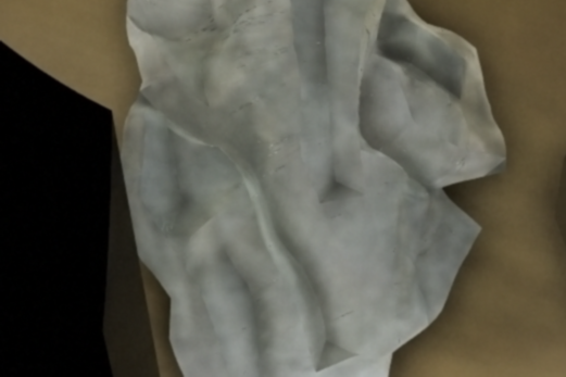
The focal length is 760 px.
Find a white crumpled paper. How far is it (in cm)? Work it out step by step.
Pixel: (267, 128)
Opposite edges: (127, 116), (492, 116)
Size in pixels = 492 - 127 = 365 px
Physical size ~ 5.1 cm
Depth = focal length * physical size / size in pixels = 760 * 5.1 / 365 = 10.6 cm
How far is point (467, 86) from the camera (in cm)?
10.9
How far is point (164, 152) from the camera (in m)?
0.10
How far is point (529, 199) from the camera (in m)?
0.13
